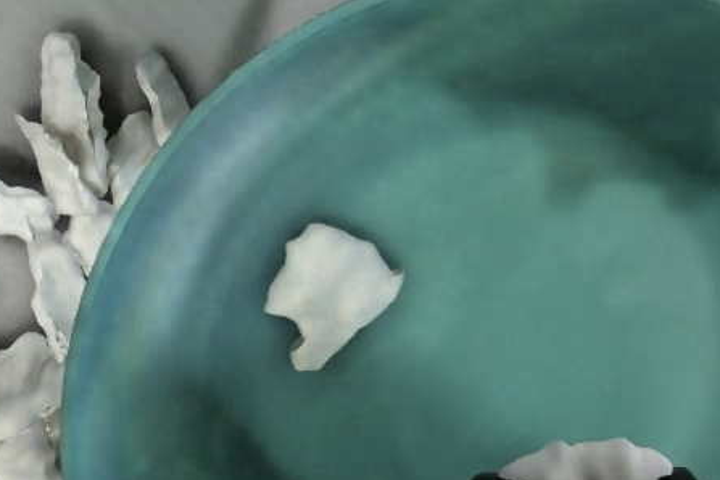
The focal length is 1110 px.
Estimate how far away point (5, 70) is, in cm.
24.8
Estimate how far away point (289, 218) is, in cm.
24.7
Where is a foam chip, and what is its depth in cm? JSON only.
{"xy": [334, 273], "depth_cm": 24.8}
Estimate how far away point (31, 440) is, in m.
0.258
